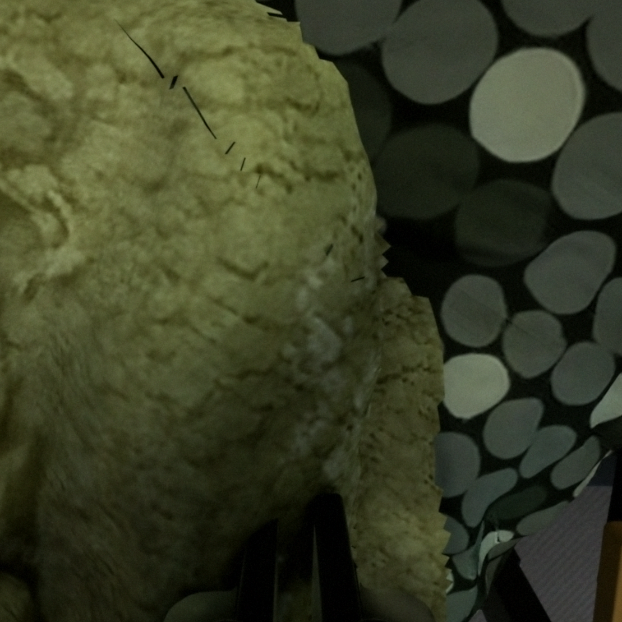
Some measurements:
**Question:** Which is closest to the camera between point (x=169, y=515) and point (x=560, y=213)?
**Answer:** point (x=169, y=515)

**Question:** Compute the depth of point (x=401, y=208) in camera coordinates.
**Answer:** 28.5 centimeters

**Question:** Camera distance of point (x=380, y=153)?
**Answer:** 27.7 centimeters

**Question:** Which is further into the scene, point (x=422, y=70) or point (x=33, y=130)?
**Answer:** point (x=422, y=70)

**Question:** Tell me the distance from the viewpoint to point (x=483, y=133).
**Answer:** 26.8 centimeters

